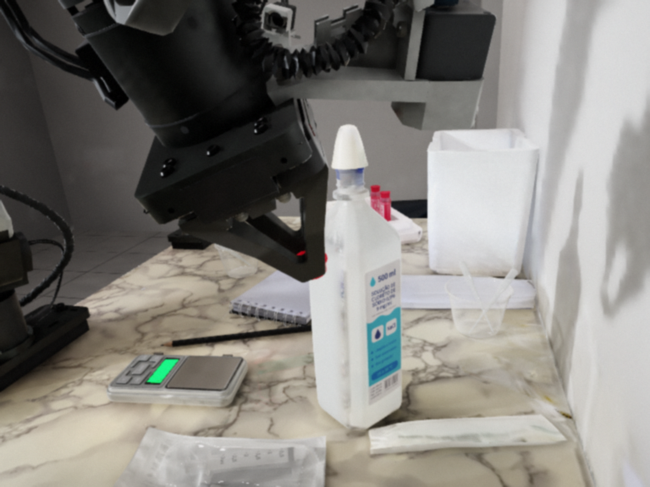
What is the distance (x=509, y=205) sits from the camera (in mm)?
596

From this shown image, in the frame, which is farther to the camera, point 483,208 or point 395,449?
point 483,208

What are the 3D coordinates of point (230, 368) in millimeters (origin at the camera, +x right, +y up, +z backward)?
(-90, -119, -446)

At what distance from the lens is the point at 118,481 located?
324 mm

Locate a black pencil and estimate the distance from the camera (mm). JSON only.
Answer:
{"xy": [237, 337], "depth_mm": 521}

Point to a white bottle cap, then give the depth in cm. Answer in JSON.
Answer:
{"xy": [347, 143], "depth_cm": 32.2}

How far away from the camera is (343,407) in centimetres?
37.0

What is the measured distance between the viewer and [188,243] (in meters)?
0.83

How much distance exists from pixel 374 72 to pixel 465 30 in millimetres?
37

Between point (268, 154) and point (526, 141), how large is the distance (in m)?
0.56

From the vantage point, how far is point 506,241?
2.010 ft

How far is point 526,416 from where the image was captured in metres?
0.38

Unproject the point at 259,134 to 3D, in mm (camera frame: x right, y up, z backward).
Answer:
(-23, 38, -162)

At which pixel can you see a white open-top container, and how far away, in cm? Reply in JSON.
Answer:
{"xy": [481, 210], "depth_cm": 60.8}

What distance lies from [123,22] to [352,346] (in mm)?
270

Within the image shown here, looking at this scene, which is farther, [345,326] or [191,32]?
[345,326]

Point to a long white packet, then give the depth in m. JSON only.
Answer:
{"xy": [468, 429], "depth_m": 0.360}

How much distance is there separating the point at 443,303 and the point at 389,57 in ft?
1.38

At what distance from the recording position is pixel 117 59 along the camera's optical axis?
6.31 inches

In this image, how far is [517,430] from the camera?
1.171ft

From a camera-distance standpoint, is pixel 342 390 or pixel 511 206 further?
pixel 511 206

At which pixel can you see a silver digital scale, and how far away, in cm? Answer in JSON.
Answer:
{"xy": [194, 375], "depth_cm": 43.8}

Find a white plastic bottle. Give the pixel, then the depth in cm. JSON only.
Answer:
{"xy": [363, 371], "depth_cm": 35.3}
